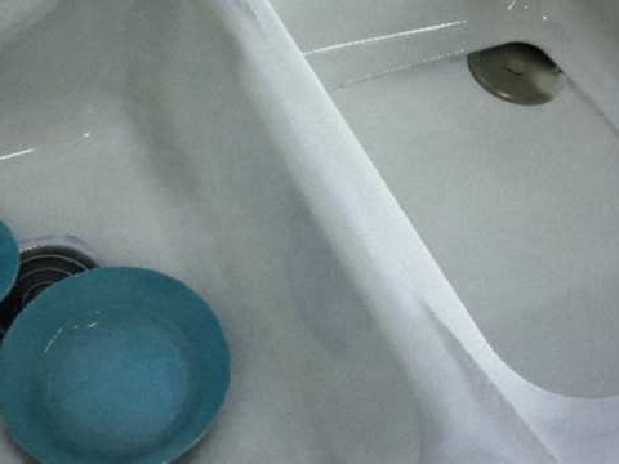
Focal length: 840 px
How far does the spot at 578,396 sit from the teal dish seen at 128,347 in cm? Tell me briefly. Between the teal dish seen at 128,347 and the spot at 578,396, the distance is 31.0 cm.
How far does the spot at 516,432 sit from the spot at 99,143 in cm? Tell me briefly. Between the spot at 99,143 and the spot at 516,432, the distance is 40.4 cm.
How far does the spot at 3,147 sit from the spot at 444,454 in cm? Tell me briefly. Between the spot at 444,454 and the spot at 3,147, the distance is 41.5 cm.
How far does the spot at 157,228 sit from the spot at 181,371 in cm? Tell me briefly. Between the spot at 181,371 and the spot at 157,228, the distance is 11.6 cm.
